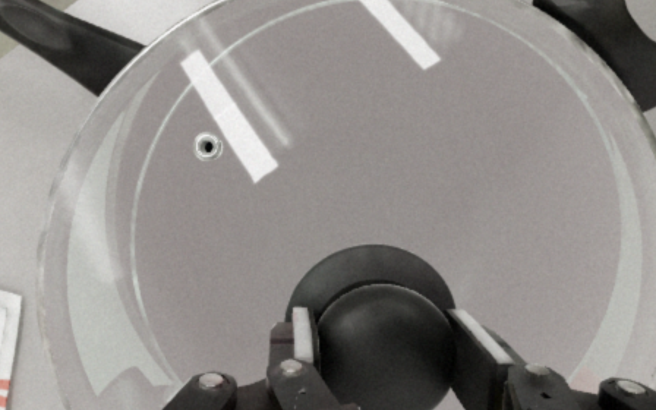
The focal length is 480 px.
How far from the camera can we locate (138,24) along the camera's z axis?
1.026ft

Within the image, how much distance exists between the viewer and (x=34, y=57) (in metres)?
0.31

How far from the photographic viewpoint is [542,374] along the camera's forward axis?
0.12 meters

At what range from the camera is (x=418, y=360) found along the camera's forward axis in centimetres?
14.3

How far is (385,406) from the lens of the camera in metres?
0.15

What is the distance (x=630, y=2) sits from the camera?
1.128 feet

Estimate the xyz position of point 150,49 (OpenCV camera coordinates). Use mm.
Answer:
(-63, -55, 159)

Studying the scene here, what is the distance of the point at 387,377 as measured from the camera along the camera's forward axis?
142 mm

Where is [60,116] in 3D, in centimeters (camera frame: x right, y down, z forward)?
(-19.0, -6.3, 31.8)

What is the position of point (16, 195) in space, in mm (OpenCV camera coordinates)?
(-225, -7, 325)

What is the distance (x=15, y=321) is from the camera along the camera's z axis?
1.107 feet

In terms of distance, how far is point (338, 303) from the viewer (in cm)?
14.6
